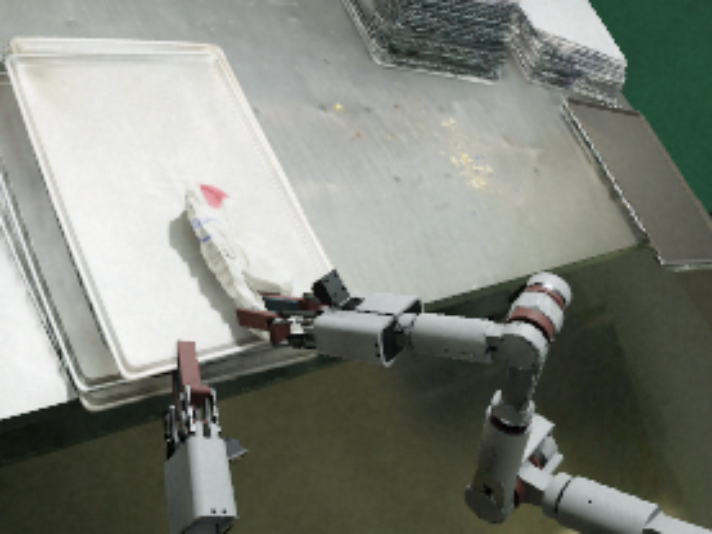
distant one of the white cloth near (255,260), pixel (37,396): The white cloth near (255,260).
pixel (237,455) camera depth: 0.820 meters.
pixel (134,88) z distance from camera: 1.059 meters.
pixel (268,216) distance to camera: 1.056 meters.
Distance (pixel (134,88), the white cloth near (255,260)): 0.305 meters.
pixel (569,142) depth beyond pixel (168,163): 0.749 meters.
